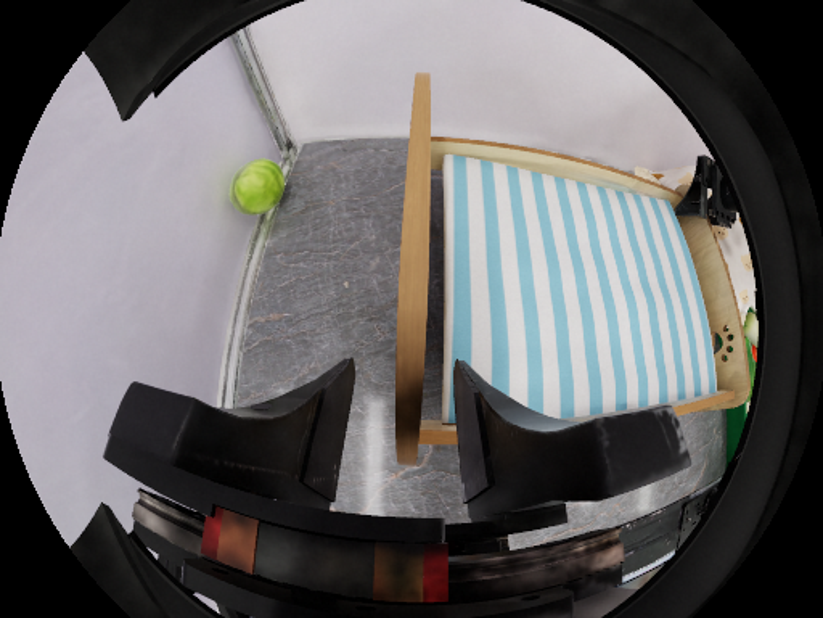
### How far left/right must the TCP travel to sit in line with the wooden pet bed at pixel (544, 258)? Round it.
16 centimetres right

### The green cabbage ball at pixel (267, 177), left or right of the fingertips, and how much? Round it.
24 centimetres left

### fingers to the spot at (621, 338) how far
Round it.
around 30 centimetres

### Ignoring left-right and up-down, how far ahead of the fingers along the approach axis is the wooden pet bed at pixel (544, 258)? Round it.
around 18 centimetres

### am i left of the spot at (545, 247)
yes

### Is the spot at (614, 295) within a radius of 54 centimetres around the gripper fingertips?
yes

